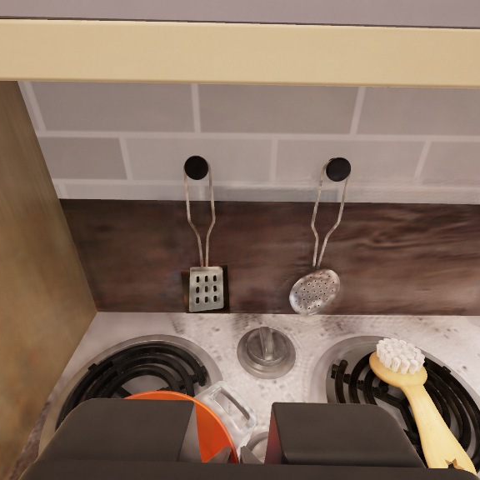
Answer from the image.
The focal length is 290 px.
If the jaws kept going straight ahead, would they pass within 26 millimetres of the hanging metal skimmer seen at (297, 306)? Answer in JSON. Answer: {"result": false}
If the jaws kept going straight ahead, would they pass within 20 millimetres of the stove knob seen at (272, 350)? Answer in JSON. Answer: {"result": false}
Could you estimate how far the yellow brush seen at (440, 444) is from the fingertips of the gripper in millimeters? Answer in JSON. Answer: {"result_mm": 142}
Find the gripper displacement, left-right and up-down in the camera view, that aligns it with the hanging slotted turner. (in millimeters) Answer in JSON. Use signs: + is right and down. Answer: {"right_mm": -27, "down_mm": -37}
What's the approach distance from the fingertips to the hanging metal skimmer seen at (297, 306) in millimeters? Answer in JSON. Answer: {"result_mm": 151}
